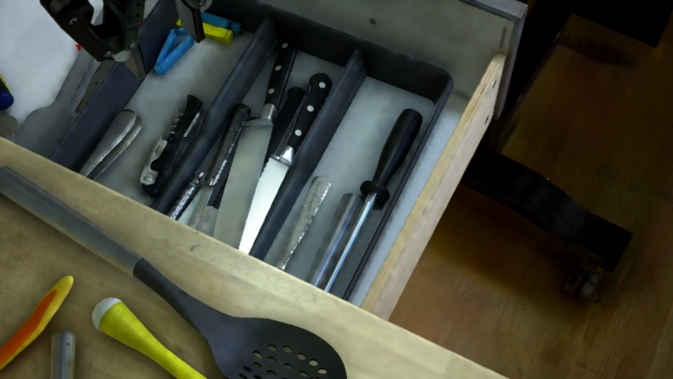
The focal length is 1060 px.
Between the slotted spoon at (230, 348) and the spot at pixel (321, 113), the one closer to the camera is the slotted spoon at (230, 348).
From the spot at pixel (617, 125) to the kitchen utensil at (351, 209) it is 1.064 m.
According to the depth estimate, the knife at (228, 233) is 1.050 m from the camera.
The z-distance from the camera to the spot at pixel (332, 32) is 1.162 m.
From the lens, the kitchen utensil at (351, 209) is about 1.073 m away.
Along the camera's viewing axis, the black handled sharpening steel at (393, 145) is 1.106 m out.
